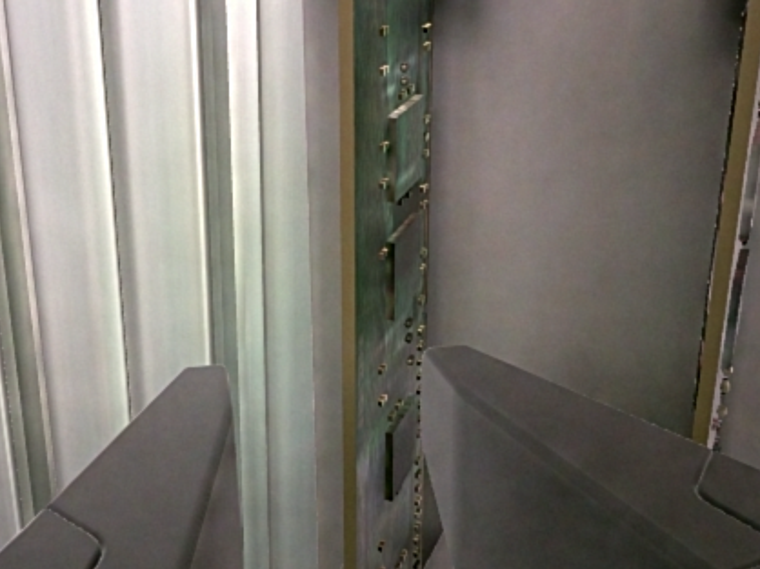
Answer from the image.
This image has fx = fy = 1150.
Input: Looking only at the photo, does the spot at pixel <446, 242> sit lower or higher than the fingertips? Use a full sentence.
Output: The spot at pixel <446, 242> is higher in the photo.
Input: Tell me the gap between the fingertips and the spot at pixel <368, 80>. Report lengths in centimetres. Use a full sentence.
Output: The spot at pixel <368, 80> lies roughly 3.3 cm from the fingertips.
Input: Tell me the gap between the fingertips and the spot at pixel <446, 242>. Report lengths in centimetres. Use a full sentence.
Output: The spot at pixel <446, 242> lies roughly 4.2 cm from the fingertips.
